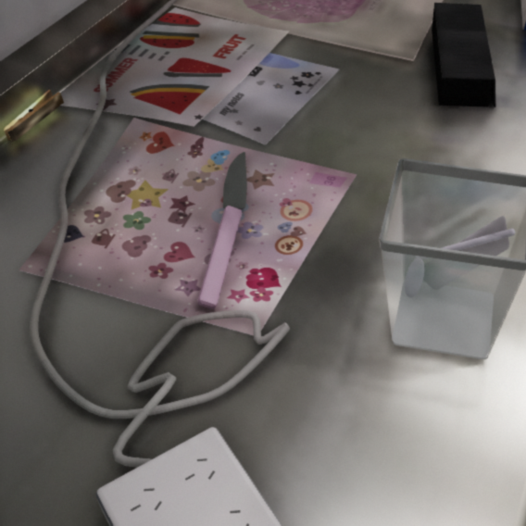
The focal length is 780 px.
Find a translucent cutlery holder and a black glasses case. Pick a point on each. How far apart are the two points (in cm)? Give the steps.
Translucent cutlery holder: pixel (474, 292), depth ≈ 49.6 cm
Black glasses case: pixel (473, 70), depth ≈ 77.1 cm
Difference in the image plane ≈ 21.2 cm
Depth difference = 77.1 - 49.6 = 27.5 cm
Distance = sqrt(difference in the image plane^2 + depth difference^2) = sqrt(21.2^2 + 27.5^2) = 34.7 cm
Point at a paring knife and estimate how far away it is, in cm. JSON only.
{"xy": [238, 195], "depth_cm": 66.6}
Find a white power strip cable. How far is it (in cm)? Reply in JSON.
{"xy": [274, 341], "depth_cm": 54.9}
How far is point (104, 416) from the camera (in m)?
0.513
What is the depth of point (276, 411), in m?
0.524
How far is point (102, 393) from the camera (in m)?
0.531
